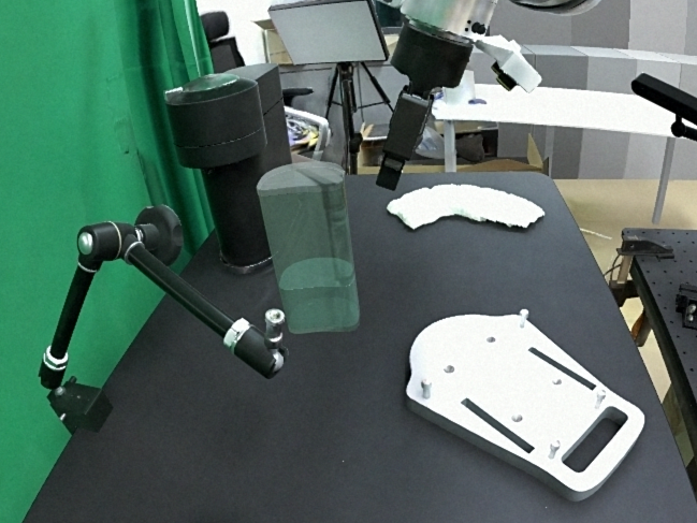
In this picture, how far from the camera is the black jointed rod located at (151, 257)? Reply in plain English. The black jointed rod located at (151, 257) sits 43.7 cm from the camera.
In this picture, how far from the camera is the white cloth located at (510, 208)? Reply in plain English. The white cloth located at (510, 208) sits 81.7 cm from the camera.
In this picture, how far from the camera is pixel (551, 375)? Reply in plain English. Pixel (551, 375) sits 48.1 cm from the camera.
